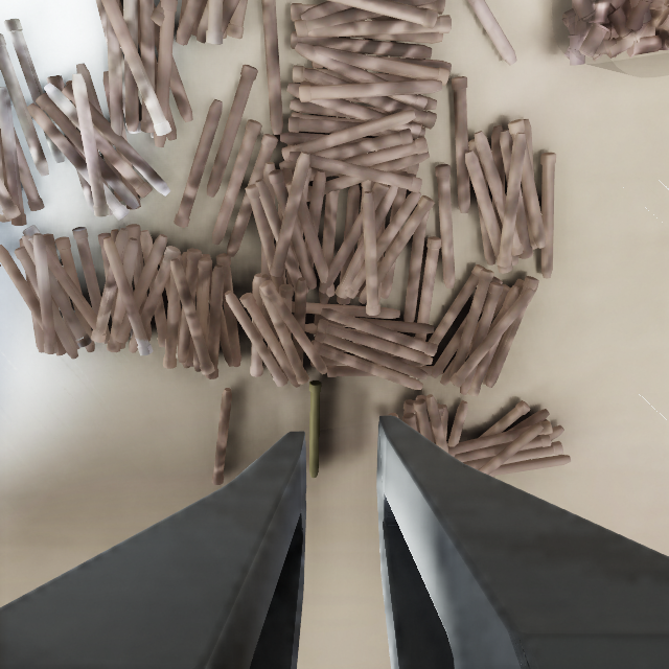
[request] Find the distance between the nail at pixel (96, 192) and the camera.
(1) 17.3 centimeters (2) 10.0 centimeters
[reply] (2)
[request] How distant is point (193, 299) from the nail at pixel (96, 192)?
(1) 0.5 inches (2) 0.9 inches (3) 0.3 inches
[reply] (2)
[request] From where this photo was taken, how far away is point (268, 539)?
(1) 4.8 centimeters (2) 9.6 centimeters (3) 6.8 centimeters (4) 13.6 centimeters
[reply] (3)
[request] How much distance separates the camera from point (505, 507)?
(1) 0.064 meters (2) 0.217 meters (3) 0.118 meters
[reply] (1)
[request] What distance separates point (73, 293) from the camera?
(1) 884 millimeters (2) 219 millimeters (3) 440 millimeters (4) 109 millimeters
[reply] (4)
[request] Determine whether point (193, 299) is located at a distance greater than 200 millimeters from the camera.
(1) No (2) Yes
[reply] (1)
